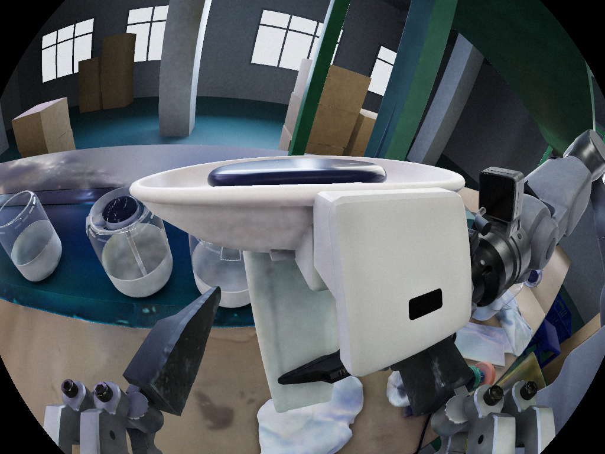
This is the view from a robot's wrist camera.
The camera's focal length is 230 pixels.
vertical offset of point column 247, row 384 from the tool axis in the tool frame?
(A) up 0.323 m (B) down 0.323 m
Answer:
(B) down 0.323 m
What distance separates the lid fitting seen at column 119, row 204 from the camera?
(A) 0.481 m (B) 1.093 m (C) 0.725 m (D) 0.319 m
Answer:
(D) 0.319 m
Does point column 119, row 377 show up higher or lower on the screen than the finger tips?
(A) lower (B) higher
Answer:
(A) lower
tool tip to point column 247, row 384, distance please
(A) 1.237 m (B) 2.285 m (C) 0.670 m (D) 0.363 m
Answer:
(D) 0.363 m
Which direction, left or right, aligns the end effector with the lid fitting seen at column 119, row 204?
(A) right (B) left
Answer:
(B) left
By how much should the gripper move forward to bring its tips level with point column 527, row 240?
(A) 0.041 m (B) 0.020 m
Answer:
(A) 0.041 m
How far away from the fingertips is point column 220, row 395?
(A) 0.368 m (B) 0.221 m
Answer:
(A) 0.368 m
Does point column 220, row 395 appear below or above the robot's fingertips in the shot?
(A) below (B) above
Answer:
(A) below
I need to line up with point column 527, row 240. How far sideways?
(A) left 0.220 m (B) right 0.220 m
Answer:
(B) right 0.220 m
